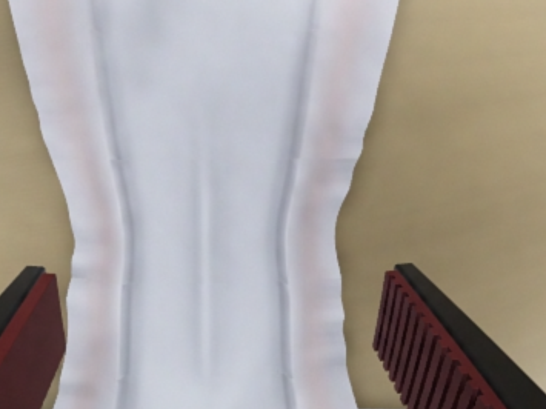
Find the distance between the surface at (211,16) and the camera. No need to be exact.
17cm
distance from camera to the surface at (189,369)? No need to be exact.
18cm
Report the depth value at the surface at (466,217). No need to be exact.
20cm
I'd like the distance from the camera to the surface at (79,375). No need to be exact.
17cm
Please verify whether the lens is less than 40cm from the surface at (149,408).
Yes
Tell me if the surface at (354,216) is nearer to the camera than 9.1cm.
No
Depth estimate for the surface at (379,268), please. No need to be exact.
19cm
